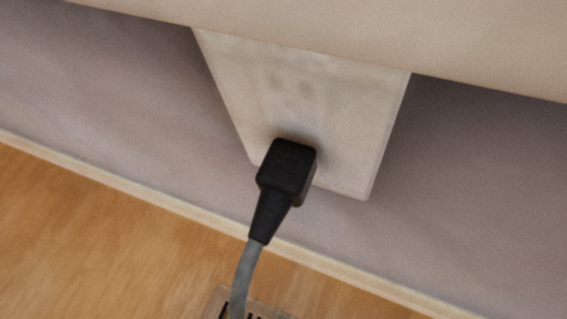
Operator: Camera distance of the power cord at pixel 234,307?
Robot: 13.7 cm or so.
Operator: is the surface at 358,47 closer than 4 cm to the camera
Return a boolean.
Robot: false
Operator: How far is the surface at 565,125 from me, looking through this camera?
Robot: Its depth is about 9.4 cm.
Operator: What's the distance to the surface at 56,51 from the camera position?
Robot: The camera is 19.2 cm from the surface at 56,51.
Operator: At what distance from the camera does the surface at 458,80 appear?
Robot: Maybe 7.4 cm.
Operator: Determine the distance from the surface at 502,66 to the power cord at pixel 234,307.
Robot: The distance is about 13.0 cm.
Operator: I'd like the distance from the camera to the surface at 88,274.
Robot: Roughly 50.8 cm.
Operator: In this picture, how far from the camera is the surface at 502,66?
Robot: The surface at 502,66 sits about 6.7 cm away.
